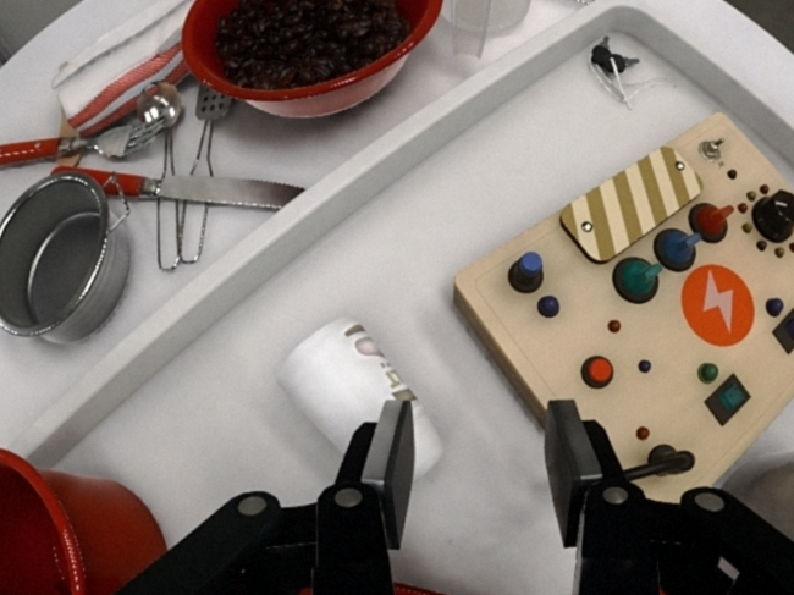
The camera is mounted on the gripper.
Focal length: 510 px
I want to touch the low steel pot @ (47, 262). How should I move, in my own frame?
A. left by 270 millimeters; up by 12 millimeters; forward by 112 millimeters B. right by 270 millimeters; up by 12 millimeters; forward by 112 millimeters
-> A. left by 270 millimeters; up by 12 millimeters; forward by 112 millimeters
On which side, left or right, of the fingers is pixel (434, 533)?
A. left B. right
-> A. left
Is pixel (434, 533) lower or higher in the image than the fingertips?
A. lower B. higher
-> A. lower
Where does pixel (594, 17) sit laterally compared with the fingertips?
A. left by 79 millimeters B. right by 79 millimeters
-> B. right by 79 millimeters
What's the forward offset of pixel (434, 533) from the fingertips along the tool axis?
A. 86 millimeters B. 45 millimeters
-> B. 45 millimeters
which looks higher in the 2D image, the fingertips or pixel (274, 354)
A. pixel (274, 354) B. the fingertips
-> A. pixel (274, 354)
